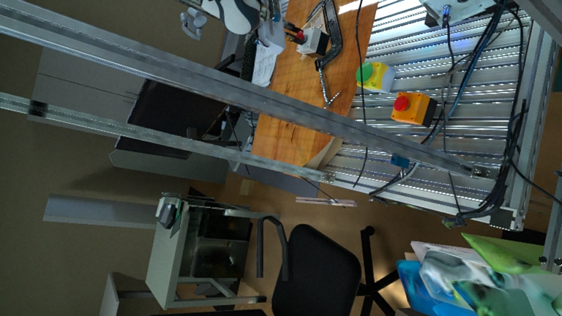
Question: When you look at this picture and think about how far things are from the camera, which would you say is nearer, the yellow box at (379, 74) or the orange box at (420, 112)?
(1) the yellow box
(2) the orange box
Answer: (2)

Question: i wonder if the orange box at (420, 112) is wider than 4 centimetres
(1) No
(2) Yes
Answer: (2)

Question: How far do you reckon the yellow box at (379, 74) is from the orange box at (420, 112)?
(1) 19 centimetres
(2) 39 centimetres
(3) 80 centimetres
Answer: (1)

